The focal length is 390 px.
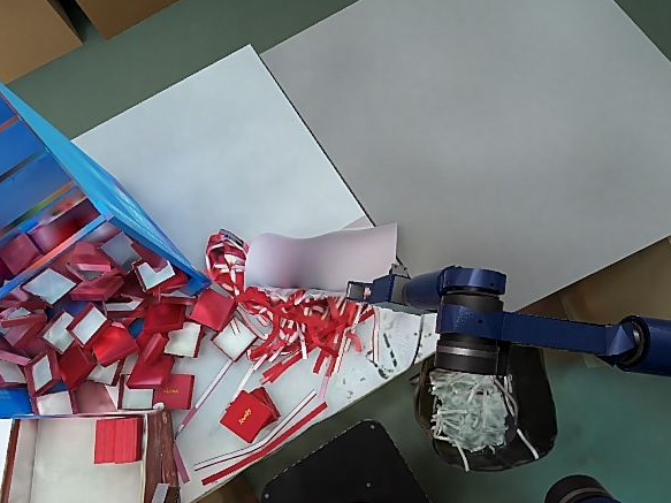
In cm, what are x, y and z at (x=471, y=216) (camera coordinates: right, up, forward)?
(38.7, 8.9, 111.1)

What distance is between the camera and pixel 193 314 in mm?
1039

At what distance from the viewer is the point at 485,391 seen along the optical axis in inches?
51.08

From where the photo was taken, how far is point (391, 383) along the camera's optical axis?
165.6cm

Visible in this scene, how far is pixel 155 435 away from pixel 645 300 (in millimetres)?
1500

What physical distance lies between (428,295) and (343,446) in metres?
1.00

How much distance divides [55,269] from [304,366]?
724mm

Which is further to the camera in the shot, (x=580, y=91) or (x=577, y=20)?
(x=577, y=20)

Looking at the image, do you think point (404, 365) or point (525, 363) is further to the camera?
point (525, 363)

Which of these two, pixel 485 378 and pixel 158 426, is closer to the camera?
pixel 158 426

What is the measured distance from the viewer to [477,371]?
0.35 metres

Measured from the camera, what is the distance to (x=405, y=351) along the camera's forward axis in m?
0.99

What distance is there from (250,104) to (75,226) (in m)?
0.62

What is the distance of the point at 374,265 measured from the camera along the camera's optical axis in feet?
3.24

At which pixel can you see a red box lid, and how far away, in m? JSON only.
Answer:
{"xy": [242, 420], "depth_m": 0.888}

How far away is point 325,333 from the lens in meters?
0.99

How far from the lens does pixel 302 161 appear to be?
122.1cm

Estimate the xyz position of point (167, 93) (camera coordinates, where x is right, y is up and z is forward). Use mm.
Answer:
(-505, 461, 1346)
